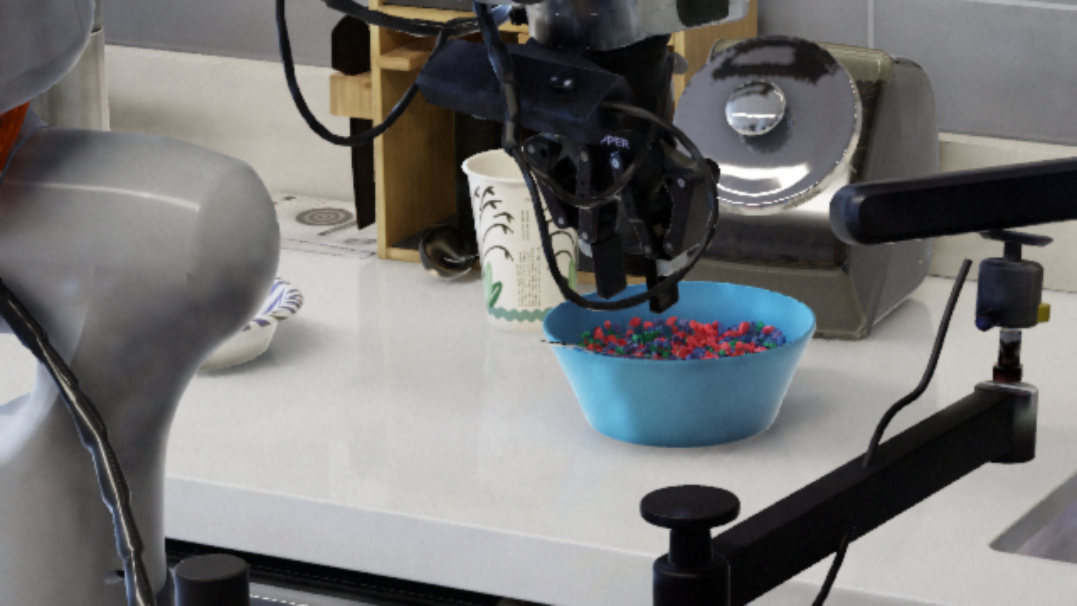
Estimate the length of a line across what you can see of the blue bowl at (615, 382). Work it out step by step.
True size ≈ 14.9 cm
Edge pixels: (560, 364), (799, 364)
Apparent size = 799 - 560 = 239 px
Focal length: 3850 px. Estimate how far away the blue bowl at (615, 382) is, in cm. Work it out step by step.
Depth = focal length × true size / apparent size = 3850 × 14.9 / 239 = 240.0 cm
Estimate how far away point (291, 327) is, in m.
2.676
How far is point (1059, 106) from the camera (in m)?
2.693
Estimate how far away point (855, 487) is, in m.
1.775
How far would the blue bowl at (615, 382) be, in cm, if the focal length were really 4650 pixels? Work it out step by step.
Depth = focal length × true size / apparent size = 4650 × 14.9 / 239 = 289.9 cm
